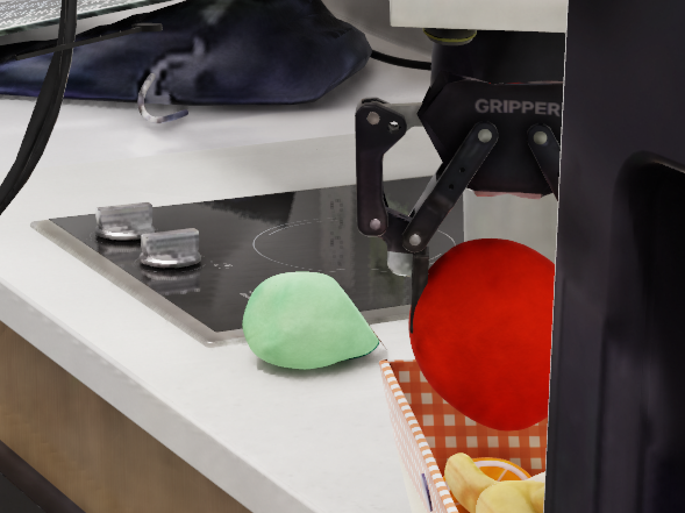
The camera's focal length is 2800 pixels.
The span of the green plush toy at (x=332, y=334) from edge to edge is 0.2 feet.
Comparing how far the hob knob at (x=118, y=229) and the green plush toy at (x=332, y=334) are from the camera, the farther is the hob knob.
